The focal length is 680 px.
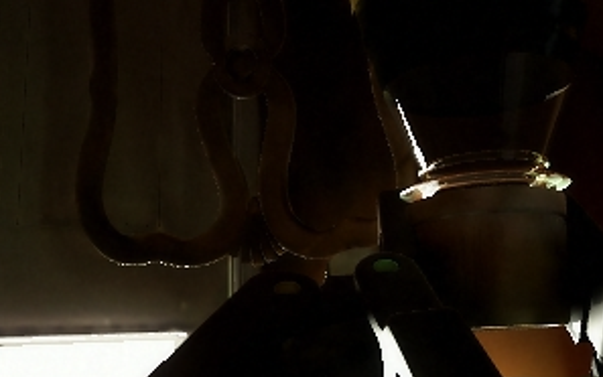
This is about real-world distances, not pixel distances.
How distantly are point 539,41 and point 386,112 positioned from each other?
0.738 metres

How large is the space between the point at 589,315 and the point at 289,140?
2.599 feet

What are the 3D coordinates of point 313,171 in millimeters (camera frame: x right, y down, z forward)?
(28, -36, 1470)

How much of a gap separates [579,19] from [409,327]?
0.275ft

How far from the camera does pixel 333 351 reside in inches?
4.72

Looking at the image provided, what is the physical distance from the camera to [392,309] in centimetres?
10.9

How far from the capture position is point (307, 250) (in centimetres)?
91.6

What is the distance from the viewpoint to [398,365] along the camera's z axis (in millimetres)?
95

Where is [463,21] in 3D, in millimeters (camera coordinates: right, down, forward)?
(32, -33, 134)

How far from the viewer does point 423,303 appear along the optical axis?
4.34 inches

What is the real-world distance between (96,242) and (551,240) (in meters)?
0.878

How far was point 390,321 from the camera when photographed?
10.0cm

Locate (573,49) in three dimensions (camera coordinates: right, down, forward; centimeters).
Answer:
(5.7, -2.9, 14.1)

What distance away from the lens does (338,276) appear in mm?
132

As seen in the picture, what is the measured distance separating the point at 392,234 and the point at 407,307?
33 millimetres

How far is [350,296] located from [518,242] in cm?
3.5

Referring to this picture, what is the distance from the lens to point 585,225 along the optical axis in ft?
0.448

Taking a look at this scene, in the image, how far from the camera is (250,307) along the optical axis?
114 millimetres
